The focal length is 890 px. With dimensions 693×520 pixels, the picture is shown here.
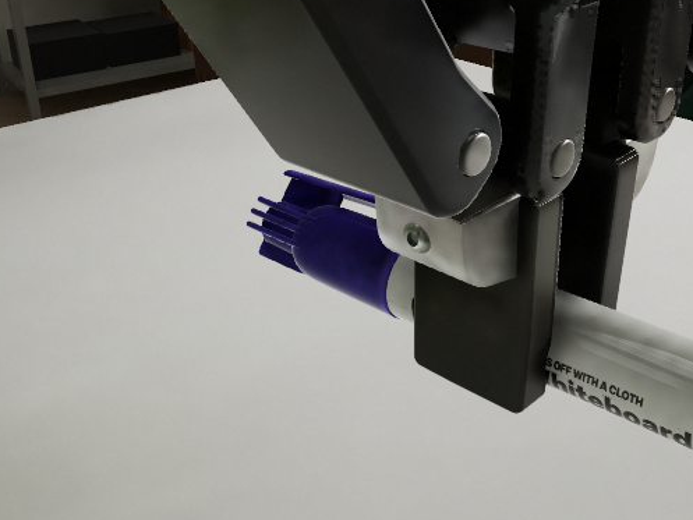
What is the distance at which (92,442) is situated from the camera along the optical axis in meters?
0.242

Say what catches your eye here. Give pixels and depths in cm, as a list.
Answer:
- whiteboard marker [629,385]: 12.7 cm

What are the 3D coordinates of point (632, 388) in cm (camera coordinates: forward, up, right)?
(12.7, -1.8, 4.0)

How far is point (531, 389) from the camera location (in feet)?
0.444

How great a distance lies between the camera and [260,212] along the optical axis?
0.176 m

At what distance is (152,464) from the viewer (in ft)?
0.766

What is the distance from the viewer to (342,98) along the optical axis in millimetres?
86

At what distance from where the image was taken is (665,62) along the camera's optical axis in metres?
0.125

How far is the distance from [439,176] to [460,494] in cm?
14.5

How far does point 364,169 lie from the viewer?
0.323ft

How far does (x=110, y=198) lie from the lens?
1.285 feet

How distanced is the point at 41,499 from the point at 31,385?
0.172 ft

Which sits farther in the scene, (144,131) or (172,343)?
(144,131)

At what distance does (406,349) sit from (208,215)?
0.425ft

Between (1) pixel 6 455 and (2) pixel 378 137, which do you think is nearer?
(2) pixel 378 137

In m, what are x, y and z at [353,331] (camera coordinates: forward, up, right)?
(0.290, -0.023, 0.002)

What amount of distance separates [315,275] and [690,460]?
12.4cm

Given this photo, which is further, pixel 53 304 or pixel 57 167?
pixel 57 167
